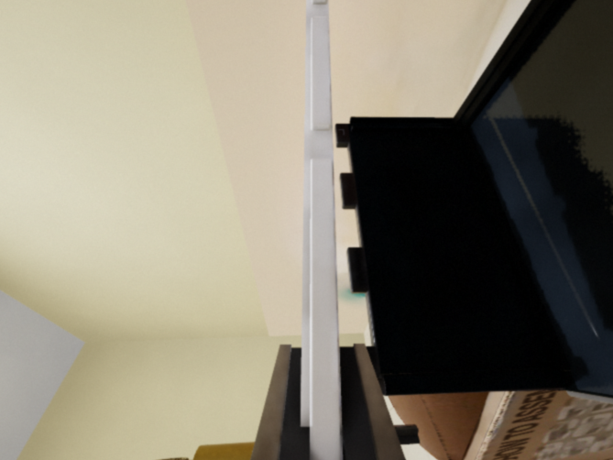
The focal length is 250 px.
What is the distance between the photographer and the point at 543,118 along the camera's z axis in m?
0.25

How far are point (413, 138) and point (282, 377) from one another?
1.299ft

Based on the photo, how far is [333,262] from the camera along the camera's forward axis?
79 mm

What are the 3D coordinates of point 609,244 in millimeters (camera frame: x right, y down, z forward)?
(256, 11, 200)

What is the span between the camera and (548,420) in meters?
0.41

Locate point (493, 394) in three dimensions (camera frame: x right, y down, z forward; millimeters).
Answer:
(291, 251, 382)

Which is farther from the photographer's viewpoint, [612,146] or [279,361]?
[612,146]

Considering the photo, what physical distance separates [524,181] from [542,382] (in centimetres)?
20.9

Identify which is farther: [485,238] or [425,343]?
[485,238]

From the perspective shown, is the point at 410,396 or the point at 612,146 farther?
the point at 410,396

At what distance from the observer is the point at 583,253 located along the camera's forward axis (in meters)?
0.22

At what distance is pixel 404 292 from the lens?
282mm

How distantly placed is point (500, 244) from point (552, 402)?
307mm

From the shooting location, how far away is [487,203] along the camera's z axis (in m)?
0.33

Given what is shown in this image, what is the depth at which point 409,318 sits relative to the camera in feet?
0.89

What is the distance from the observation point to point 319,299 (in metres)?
0.08

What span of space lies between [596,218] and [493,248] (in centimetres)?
10.4
